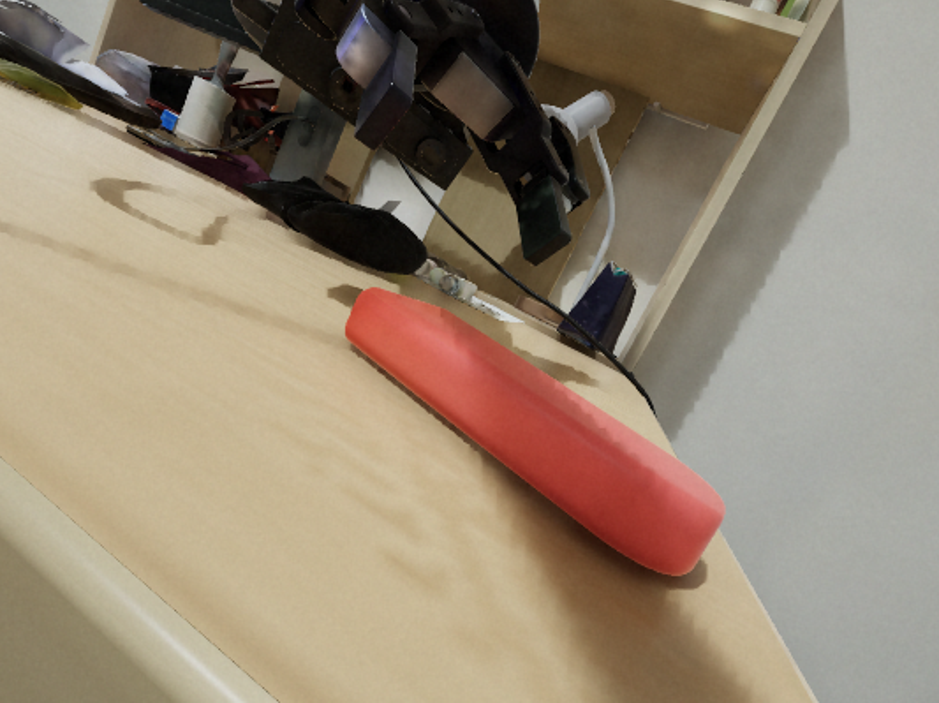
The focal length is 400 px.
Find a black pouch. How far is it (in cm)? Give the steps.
Pixel: (309, 215)
Edges: (248, 198), (424, 245)
Apparent size = √((424 − 248)² + (245 − 198)²) = 182 px
Actual size ≈ 14.7 cm
Depth = focal length × actual size / apparent size = 400 × 14.7 / 182 = 32.3 cm
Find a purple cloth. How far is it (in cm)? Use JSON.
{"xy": [231, 173], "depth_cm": 48.6}
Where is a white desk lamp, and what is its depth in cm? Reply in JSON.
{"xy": [573, 118], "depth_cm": 63.0}
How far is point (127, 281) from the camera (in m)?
0.09
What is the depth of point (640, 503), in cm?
7.4
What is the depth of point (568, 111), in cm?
63.2
